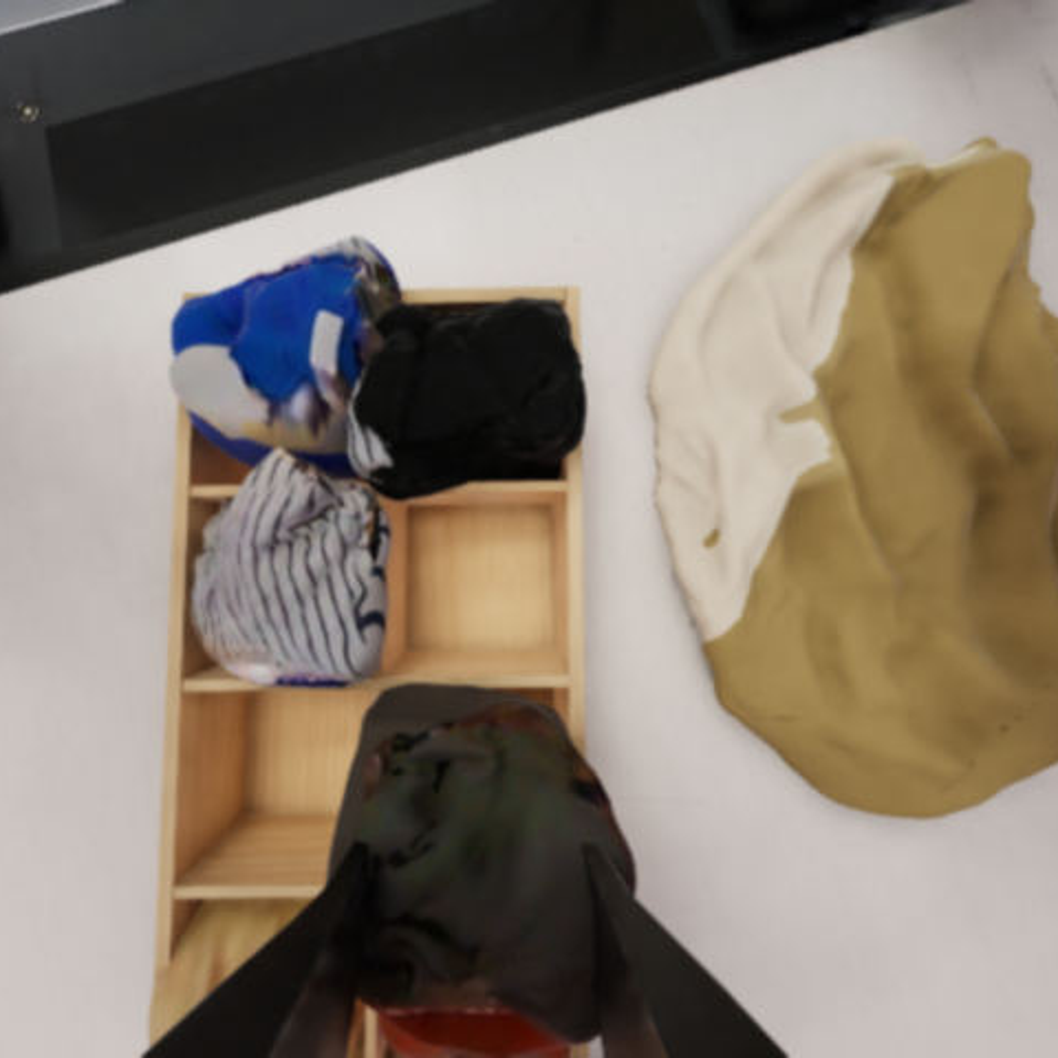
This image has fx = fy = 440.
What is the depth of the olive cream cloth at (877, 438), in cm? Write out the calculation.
Actual size: about 26.9 cm
Edge pixels: (760, 211), (1048, 769)
Apparent size = sqrt((1048 - 760)^2 + (769 - 211)^2) = 628 px
Distance = focal length * actual size / apparent size = 440 * 26.9 / 628 = 18.8 cm
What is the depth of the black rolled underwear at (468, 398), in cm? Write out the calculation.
Actual size: about 8.2 cm
Edge pixels: (348, 403), (586, 394)
Apparent size = sqrt((586 - 348)^2 + (403 - 394)^2) = 238 px
Distance = focal length * actual size / apparent size = 440 * 8.2 / 238 = 15.2 cm
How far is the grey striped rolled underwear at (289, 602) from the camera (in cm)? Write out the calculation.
Actual size: about 8.5 cm
Edge pixels: (287, 687), (294, 451)
Apparent size = sqrt((294 - 287)^2 + (687 - 451)^2) = 236 px
Distance = focal length * actual size / apparent size = 440 * 8.5 / 236 = 15.8 cm
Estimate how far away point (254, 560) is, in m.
0.15
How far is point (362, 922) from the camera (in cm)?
10.7
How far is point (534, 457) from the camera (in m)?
0.17
